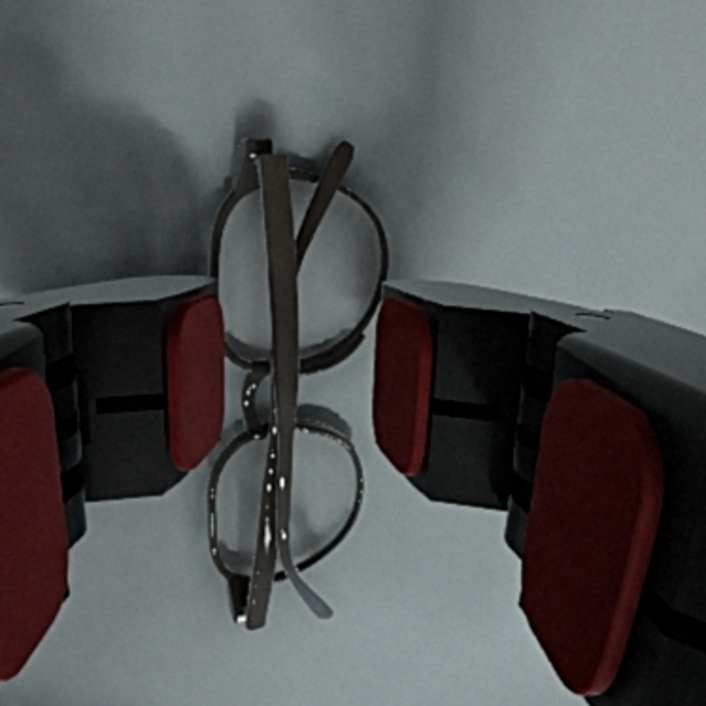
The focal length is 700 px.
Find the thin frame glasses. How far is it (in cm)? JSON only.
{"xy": [268, 506], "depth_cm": 18.3}
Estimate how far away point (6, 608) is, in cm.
7.4
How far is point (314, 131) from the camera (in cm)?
16.7
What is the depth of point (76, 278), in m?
0.167
